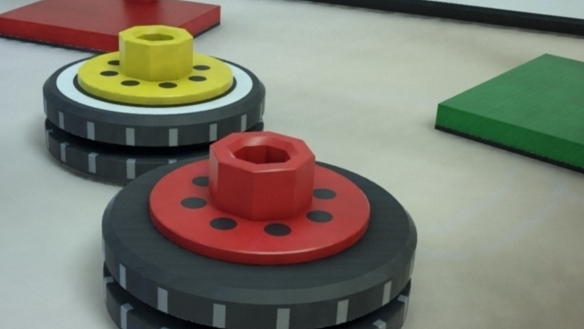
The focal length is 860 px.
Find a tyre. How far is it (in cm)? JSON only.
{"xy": [375, 277], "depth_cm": 17.6}
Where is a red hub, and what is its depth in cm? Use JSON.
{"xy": [246, 218], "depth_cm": 18.7}
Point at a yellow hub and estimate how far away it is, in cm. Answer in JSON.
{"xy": [158, 61], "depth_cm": 26.8}
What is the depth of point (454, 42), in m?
0.426
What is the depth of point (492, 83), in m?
0.334
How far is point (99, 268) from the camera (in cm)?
21.6
